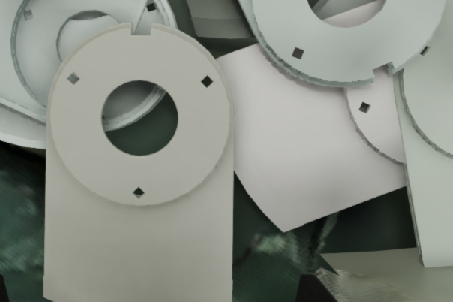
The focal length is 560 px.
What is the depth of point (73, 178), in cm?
16.2
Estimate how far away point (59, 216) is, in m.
0.164
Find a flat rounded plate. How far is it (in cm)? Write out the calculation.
Position in the image: (190, 229)
Opposite edges: (45, 170), (233, 172)
Size in pixels = √((233 - 45)² + (172 - 170)²) = 188 px
Real size ≈ 5.5 cm
Distance = focal length × real size / size in pixels = 560 × 5.5 / 188 = 16.4 cm
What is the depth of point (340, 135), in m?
0.163
